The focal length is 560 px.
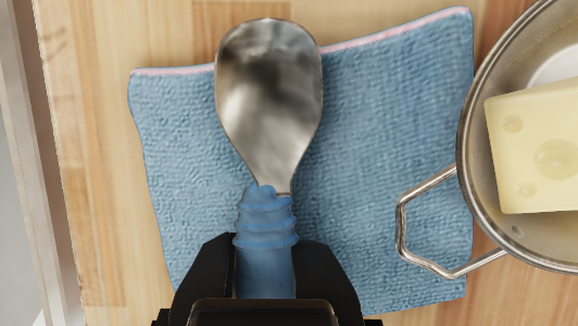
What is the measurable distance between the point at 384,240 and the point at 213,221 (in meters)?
0.059

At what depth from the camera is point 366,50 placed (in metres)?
0.169

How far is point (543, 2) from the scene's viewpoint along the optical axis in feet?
0.466

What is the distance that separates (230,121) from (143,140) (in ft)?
0.120

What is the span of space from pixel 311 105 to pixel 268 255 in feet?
0.150

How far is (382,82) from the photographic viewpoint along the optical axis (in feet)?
0.569

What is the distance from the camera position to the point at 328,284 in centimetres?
14.9

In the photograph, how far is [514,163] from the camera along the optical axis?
0.567 ft

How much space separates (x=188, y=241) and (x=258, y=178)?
4.7 centimetres

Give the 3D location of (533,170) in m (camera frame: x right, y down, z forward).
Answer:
(0.073, 0.002, 0.171)

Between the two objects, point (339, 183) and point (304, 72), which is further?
point (339, 183)

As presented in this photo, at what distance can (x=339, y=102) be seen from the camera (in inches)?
6.92

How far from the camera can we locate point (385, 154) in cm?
18.4

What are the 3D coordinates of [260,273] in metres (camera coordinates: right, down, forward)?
(-0.009, 0.033, 0.167)

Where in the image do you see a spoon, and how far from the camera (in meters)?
(274, 118), 0.162 meters

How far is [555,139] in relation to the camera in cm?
16.6

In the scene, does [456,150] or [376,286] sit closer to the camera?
[456,150]

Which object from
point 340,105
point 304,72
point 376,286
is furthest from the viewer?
point 376,286
